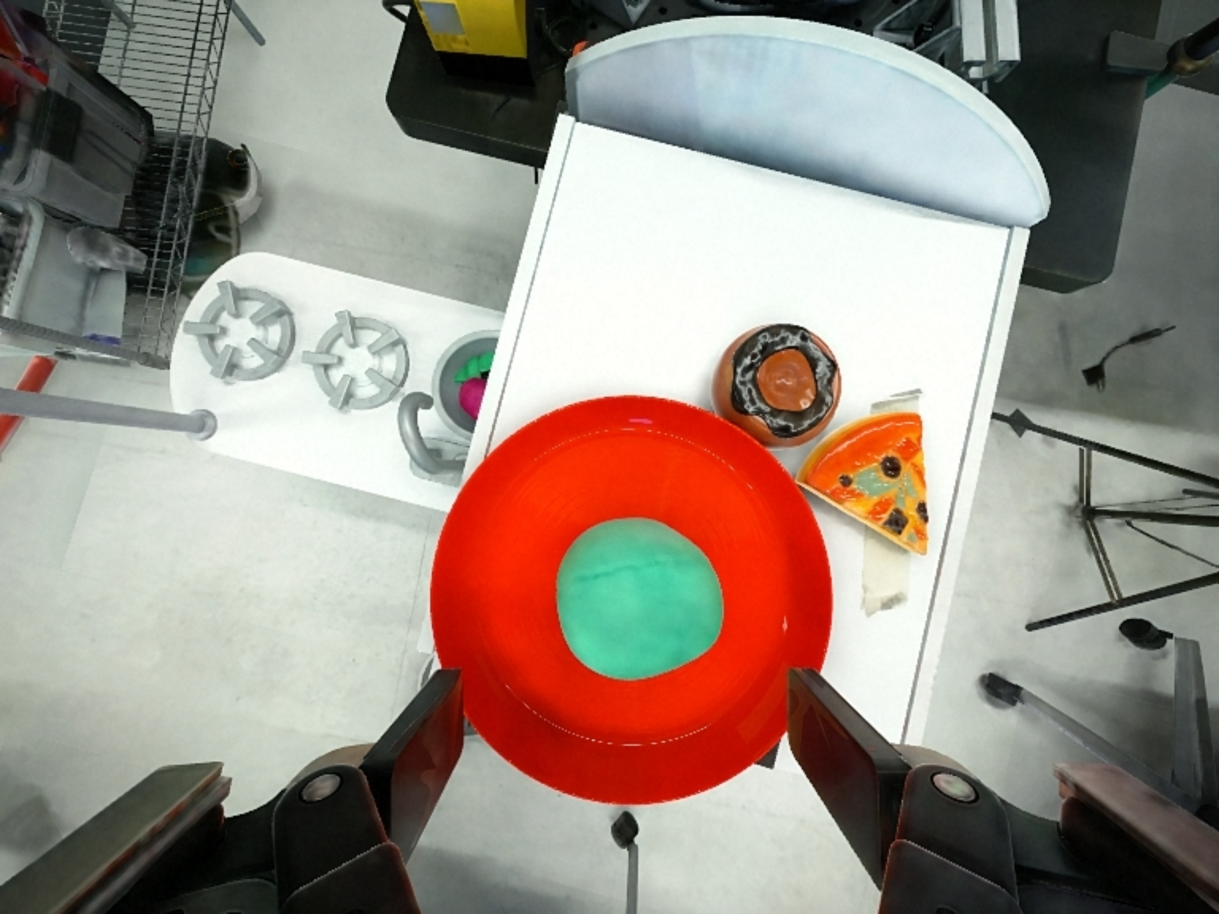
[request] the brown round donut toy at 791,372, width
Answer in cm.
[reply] 5.8
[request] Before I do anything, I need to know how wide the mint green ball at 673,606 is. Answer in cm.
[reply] 6.1
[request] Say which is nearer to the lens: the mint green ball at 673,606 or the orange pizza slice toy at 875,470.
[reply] mint green ball
